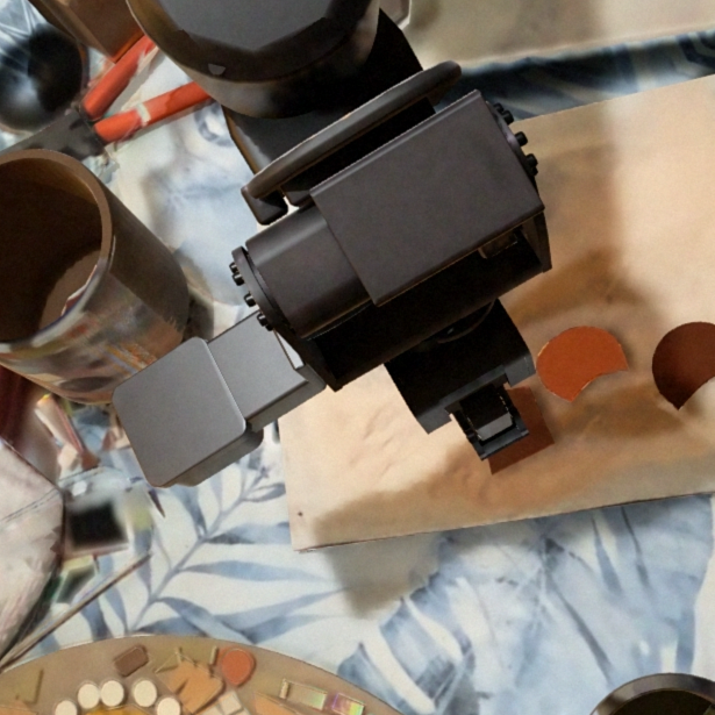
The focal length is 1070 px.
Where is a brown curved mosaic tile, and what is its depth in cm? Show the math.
Position in the image: (673, 354)
Edge pixels: (683, 324), (683, 406)
Size in pixels = 406 - 324 = 82 px
Physical size ≈ 4.3 cm
Distance = focal length · physical size / size in pixels = 1070 · 4.3 / 82 = 56.1 cm
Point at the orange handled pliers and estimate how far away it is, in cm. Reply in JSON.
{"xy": [65, 133], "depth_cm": 68.6}
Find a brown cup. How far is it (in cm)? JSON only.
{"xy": [9, 230], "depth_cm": 62.7}
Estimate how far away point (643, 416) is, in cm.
55.0
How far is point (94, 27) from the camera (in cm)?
66.5
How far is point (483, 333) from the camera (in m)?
0.425
